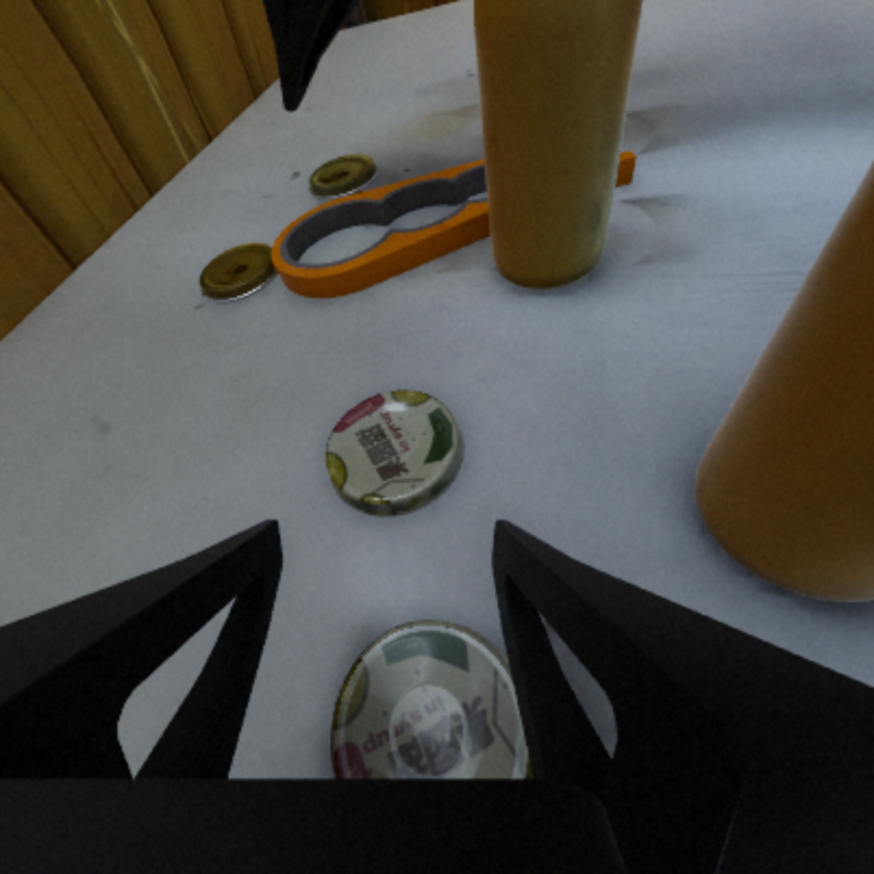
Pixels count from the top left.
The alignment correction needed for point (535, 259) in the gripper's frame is 67 mm to the right and 66 mm up.
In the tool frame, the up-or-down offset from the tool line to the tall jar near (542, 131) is 111 mm up.
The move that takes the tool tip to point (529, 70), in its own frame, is 48 mm to the right, 127 mm up and 91 mm forward.
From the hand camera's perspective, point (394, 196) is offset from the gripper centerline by 103 mm up.
